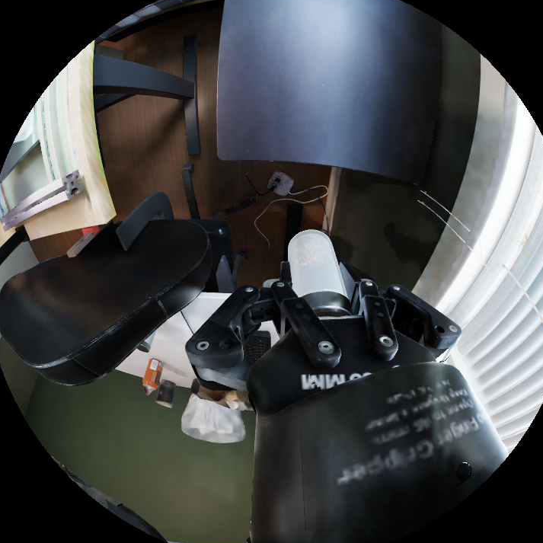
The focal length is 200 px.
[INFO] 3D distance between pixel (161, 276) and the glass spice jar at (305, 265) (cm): 27.5
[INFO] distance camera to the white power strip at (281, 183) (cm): 91.7
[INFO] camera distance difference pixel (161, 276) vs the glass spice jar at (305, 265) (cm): 17.1
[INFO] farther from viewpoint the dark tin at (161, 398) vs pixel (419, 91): dark tin at (161, 398)
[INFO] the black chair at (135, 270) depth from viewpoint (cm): 35.9
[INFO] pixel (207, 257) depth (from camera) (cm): 45.1
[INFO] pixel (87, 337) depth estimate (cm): 14.7
